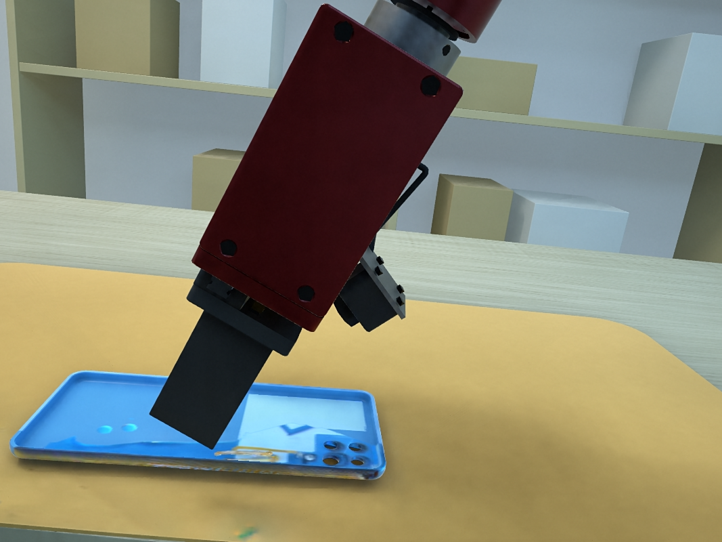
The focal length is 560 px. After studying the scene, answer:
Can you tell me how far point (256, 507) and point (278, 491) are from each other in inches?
0.52

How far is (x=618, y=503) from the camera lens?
0.258 m

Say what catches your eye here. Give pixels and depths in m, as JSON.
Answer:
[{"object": "blue phone back cover", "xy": [103, 409], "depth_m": 0.272}]

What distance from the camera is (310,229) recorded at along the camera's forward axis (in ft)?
0.528

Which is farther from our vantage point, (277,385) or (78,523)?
(277,385)

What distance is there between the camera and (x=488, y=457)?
0.921 feet

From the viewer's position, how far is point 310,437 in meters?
0.271

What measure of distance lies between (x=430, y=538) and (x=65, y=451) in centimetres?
15.5

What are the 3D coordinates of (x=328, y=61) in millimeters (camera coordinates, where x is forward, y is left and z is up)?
(148, 9, 55)

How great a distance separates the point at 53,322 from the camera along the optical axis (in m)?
0.372

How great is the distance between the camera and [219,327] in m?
0.199

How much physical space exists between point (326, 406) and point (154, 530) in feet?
0.367

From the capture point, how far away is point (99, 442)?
247 millimetres

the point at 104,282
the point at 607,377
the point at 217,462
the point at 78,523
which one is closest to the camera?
the point at 78,523

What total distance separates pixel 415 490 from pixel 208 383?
4.22 inches

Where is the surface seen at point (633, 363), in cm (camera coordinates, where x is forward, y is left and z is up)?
(41.9, -20.1, -6.8)

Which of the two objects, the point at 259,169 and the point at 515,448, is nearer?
the point at 259,169

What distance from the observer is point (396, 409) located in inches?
12.40
